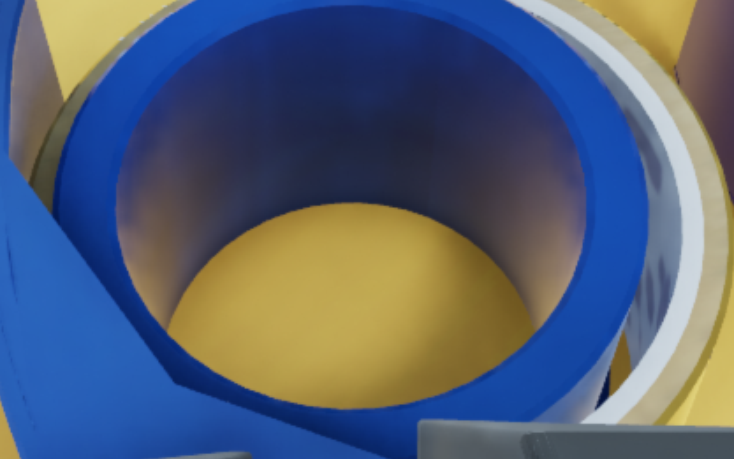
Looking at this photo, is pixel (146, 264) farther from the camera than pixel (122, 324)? Yes
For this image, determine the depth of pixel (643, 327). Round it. Roughly 22 centimeters
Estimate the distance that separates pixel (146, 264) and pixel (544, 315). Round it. Roughly 6 centimeters
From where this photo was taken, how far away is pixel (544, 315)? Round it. Roughly 23 centimeters
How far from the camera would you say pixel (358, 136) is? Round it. Roughly 23 centimeters
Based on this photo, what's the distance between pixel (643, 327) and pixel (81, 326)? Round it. Roughly 9 centimeters
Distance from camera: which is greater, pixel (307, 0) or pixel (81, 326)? Pixel (307, 0)
